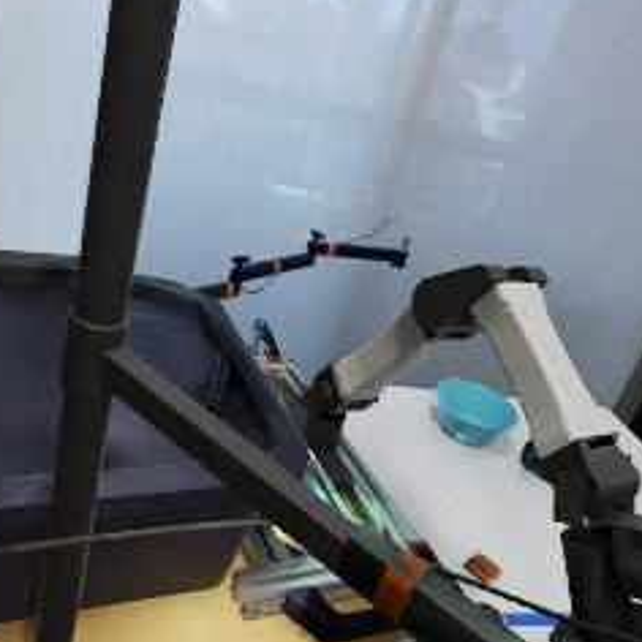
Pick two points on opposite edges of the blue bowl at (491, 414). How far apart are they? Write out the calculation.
Real size ≈ 16.8 cm
Opposite edges: (435, 396), (507, 432)
Size in the image = √((507 - 435)² + (432 - 396)²) = 80 px
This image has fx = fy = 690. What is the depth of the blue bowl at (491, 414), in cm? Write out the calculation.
Depth = focal length × real size / size in the image = 690 × 16.8 / 80 = 144.9 cm
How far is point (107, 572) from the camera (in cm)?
71.3
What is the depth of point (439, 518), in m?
1.155
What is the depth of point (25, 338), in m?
0.805
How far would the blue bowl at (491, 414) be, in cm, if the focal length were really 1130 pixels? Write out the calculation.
Depth = focal length × real size / size in the image = 1130 × 16.8 / 80 = 237.3 cm
